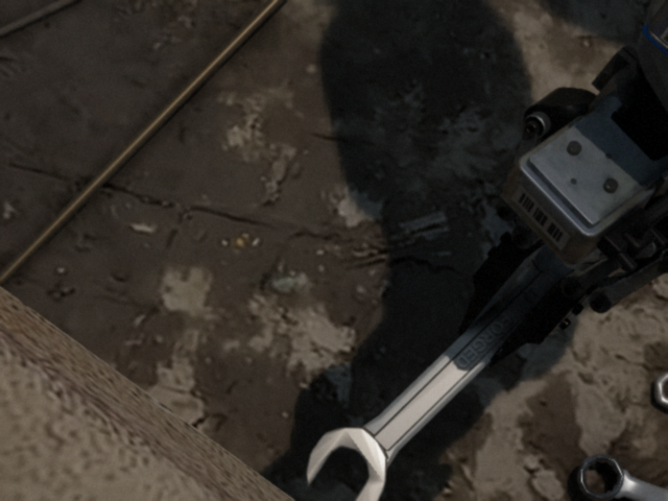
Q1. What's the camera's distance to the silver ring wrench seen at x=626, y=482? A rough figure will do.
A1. about 1.2 meters

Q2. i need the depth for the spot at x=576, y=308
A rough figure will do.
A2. about 1.0 meters

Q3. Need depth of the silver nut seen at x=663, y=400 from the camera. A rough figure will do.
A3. about 1.3 meters

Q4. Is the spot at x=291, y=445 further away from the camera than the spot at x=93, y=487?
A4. yes

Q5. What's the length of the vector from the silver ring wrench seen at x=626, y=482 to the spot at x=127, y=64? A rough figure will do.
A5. about 0.4 meters

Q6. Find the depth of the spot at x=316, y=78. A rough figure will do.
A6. about 1.3 meters

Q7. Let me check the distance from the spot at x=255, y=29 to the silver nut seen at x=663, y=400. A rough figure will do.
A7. about 0.3 meters

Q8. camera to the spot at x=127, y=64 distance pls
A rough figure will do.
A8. about 1.3 meters

